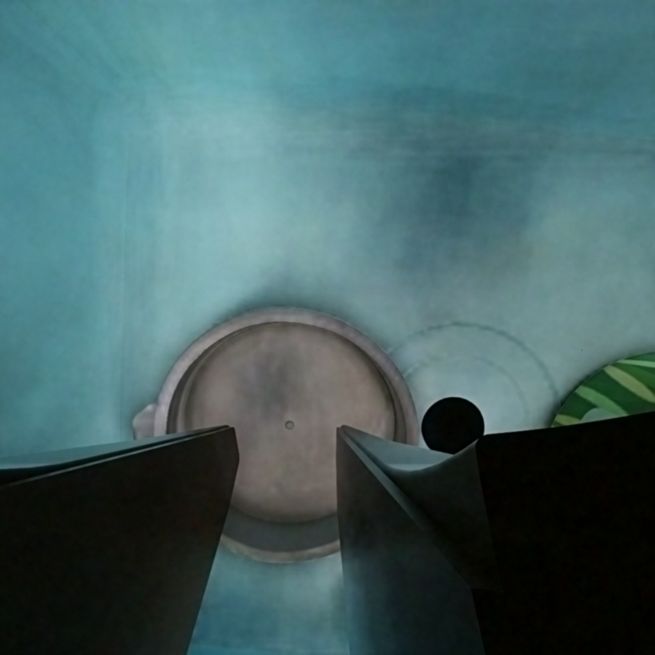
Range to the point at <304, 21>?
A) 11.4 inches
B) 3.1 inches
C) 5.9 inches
B
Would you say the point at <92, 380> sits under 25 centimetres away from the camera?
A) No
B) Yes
B
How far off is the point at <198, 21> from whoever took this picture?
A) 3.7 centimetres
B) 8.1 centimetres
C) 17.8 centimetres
B
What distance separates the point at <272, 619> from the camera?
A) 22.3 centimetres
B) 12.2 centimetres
B
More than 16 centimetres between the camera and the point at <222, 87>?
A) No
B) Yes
A
